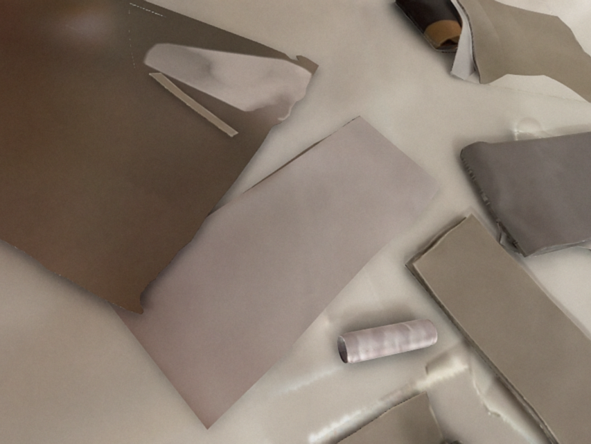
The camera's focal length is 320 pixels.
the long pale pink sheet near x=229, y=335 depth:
16.6 cm
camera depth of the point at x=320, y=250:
19.8 cm
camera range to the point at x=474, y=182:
24.7 cm
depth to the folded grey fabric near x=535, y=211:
22.7 cm
